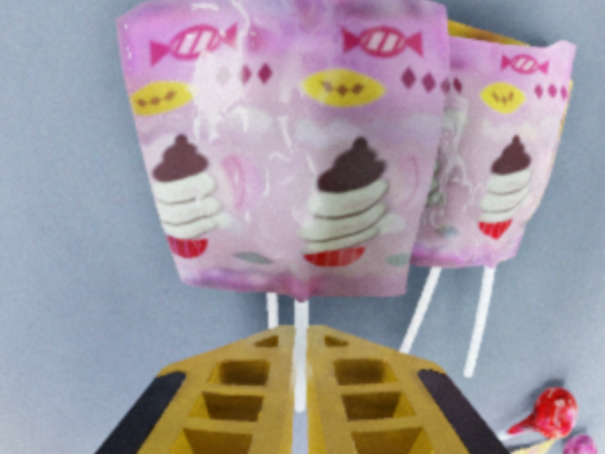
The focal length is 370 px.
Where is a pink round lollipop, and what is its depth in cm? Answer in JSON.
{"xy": [581, 446], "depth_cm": 15.8}
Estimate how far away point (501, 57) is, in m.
0.071
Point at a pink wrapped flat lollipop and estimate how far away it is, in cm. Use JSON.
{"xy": [279, 81], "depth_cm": 5.8}
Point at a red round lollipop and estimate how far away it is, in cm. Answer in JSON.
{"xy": [551, 420], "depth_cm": 12.5}
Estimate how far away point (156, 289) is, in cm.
12.0
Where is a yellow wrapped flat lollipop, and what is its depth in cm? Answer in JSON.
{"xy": [432, 279], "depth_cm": 10.4}
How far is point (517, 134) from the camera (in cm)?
7.2
